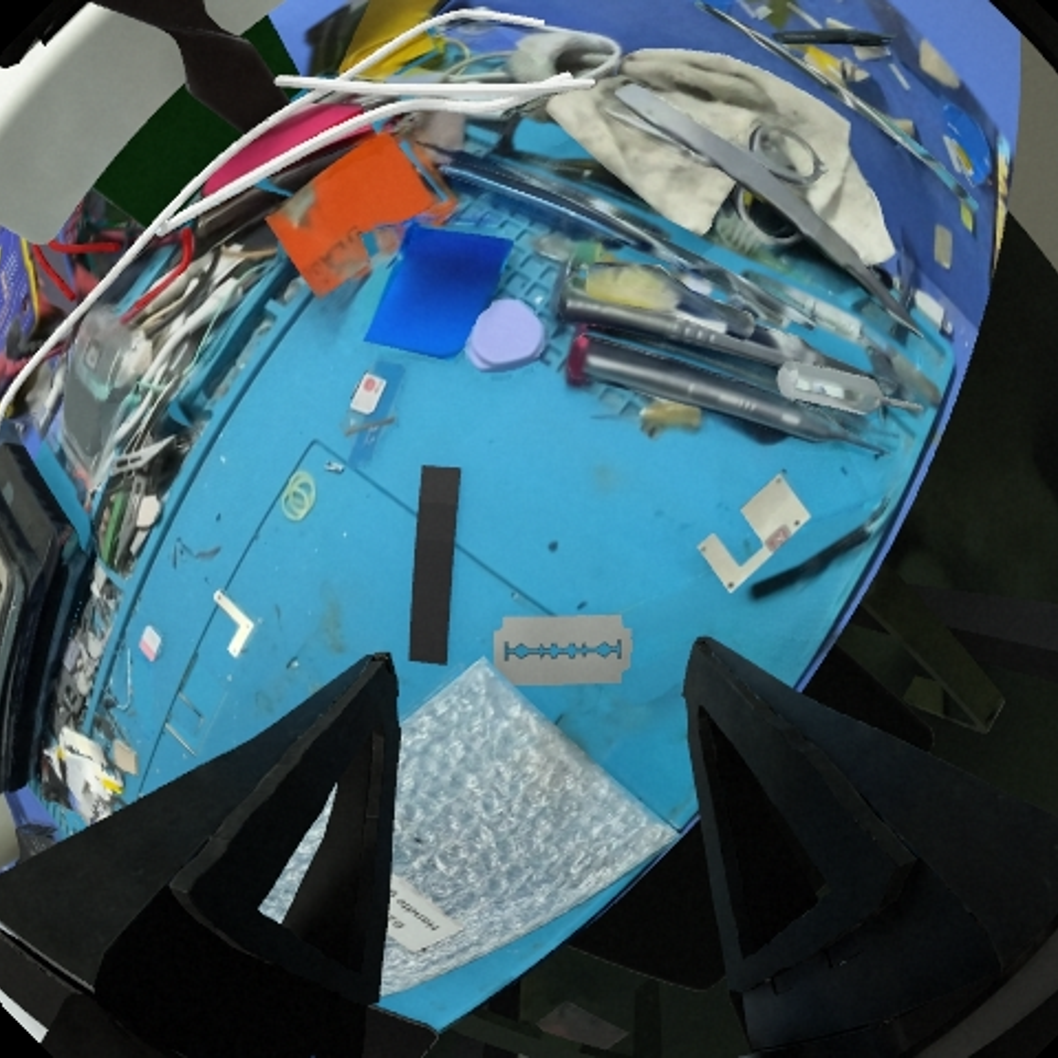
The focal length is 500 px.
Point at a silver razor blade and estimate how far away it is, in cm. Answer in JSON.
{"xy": [560, 666], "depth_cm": 14.6}
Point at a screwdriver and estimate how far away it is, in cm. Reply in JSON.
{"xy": [646, 369], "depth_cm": 13.6}
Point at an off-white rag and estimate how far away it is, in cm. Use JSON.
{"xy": [721, 109], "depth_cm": 12.2}
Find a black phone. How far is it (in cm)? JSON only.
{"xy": [38, 514], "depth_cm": 12.2}
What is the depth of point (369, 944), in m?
0.059
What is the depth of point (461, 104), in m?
0.119
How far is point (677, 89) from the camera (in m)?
0.124
